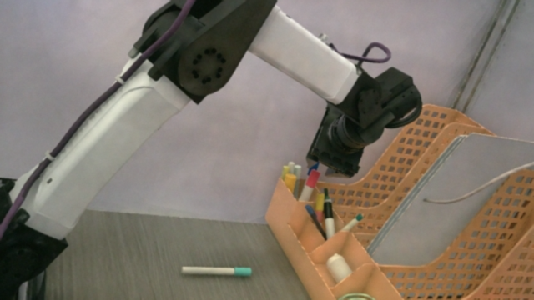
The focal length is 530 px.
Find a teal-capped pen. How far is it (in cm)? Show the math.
Location: (228, 270)
Edges: (181, 270), (251, 271)
Size in pixels = √((251 − 181)² + (271 − 270)²) = 70 px
Physical size ≈ 10.7 cm
Distance from the camera = focal length × physical size ÷ size in pixels = 530 × 10.7 ÷ 70 = 81.0 cm
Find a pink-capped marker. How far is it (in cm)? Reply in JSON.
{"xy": [312, 182], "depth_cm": 94.4}
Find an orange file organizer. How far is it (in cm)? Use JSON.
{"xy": [298, 224], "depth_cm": 90.7}
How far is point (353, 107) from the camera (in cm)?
68.0
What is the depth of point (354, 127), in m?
0.73
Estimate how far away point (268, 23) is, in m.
0.54
